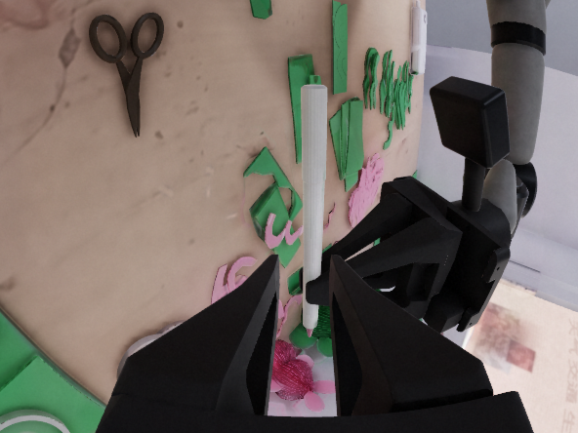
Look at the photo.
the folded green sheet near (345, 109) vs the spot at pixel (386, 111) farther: the spot at pixel (386, 111)
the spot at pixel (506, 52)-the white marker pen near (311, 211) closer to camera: the white marker pen near (311, 211)
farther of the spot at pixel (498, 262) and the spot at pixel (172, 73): the spot at pixel (172, 73)
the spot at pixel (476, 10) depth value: 89.1 cm
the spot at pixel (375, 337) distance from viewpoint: 5.4 cm
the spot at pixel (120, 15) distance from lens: 14.3 cm
